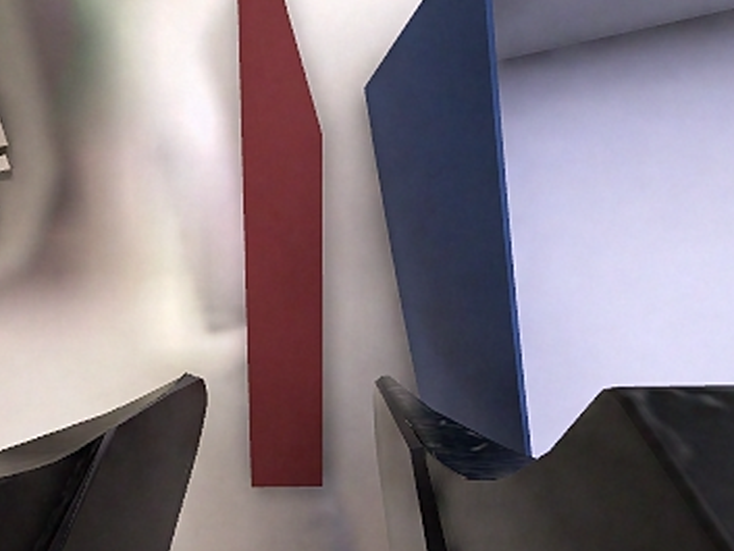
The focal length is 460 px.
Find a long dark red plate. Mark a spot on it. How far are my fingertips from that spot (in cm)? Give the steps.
Where the fingertips would meet: pixel (285, 373), depth: about 13.0 cm
Long dark red plate: pixel (265, 34), depth: about 15.7 cm
Forward = object depth - fingertip depth = 15.7 - 13.0 = 2.7 cm
Right of the fingertips: about -0.9 cm
Down from the fingertips: about -10.5 cm
Total distance = sqrt(forward^2 + right^2 + down^2) = sqrt(2.7^2 + (-0.9)^2 + (-10.5)^2) = 10.9 cm
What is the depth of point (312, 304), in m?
0.168
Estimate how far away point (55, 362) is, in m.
0.175
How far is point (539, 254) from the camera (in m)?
0.169
